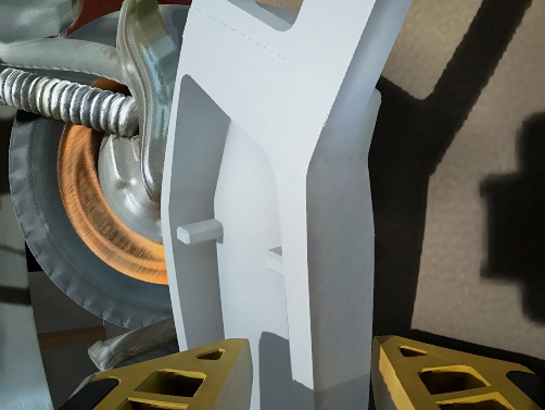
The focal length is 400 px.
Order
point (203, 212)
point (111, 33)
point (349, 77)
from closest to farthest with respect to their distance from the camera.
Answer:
1. point (349, 77)
2. point (203, 212)
3. point (111, 33)

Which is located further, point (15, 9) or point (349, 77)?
point (15, 9)

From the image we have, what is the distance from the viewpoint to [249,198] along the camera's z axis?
9.1 cm

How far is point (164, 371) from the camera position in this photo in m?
0.074

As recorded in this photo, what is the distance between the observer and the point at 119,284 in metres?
0.396

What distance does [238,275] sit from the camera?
10.3cm

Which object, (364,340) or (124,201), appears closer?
(364,340)

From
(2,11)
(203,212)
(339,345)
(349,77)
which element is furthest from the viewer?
(2,11)

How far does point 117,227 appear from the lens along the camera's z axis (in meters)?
0.424

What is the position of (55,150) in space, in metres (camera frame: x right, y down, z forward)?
(-0.226, -0.053, 0.372)

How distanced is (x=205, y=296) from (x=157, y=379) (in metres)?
0.043

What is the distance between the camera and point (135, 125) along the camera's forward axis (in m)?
0.346

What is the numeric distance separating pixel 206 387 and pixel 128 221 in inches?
14.28

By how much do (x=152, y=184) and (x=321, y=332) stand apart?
0.260 meters

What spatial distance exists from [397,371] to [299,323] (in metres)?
0.022

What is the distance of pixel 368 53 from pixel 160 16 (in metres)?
0.320

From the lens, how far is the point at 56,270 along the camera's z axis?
0.371 m

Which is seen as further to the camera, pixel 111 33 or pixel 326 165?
pixel 111 33

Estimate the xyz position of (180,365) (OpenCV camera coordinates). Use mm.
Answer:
(-19, 33, 76)

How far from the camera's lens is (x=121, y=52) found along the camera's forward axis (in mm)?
315

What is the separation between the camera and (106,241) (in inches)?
15.85

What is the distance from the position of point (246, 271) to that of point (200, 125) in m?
0.037

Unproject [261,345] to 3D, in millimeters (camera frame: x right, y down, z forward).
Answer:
(-3, 37, 102)
